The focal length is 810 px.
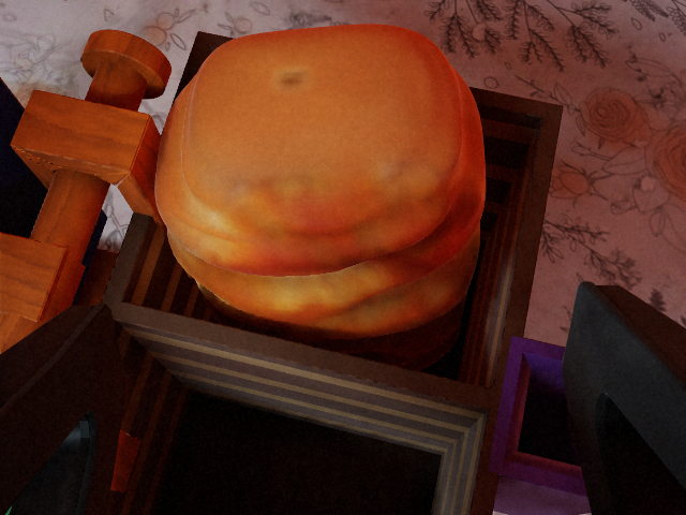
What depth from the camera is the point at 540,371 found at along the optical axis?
0.152m

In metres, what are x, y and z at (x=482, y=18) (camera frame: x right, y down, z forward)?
(0.065, -0.111, 0.376)

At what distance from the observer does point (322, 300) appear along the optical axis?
0.155 metres

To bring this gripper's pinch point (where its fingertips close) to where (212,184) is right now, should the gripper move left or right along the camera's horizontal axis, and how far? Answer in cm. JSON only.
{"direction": "left", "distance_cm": 2.2}

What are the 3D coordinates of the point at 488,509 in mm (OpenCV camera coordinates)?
(25, 44, 142)

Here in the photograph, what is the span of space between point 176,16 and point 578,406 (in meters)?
0.330

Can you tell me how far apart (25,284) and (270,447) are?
4.04 inches

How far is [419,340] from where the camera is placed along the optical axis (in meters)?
0.189

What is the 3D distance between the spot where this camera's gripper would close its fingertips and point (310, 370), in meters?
0.055

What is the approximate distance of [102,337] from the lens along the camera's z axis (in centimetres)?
9.4

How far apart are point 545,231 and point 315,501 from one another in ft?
0.560

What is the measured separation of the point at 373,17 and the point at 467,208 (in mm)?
256

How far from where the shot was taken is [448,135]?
134 mm

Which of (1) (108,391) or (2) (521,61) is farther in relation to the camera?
(2) (521,61)

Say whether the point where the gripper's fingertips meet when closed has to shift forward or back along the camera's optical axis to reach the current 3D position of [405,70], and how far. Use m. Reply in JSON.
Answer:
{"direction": "forward", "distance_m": 0.033}

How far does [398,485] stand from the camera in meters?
0.220

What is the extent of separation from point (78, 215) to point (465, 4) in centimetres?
27.9

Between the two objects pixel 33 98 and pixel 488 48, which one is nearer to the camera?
pixel 33 98

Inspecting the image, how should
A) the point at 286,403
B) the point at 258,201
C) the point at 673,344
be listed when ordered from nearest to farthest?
the point at 673,344, the point at 258,201, the point at 286,403

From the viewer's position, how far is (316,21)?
14.87 inches

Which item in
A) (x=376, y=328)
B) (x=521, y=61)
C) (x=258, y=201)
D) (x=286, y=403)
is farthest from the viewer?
(x=521, y=61)

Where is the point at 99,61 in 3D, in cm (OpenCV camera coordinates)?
(-4.7, -3.8, 15.7)

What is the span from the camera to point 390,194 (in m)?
0.132

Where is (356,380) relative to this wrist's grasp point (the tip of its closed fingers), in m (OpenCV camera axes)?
(0.002, 0.014, 0.051)

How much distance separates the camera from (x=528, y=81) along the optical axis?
364 mm

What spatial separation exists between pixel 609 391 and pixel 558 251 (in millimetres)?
257

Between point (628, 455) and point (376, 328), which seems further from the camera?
point (376, 328)
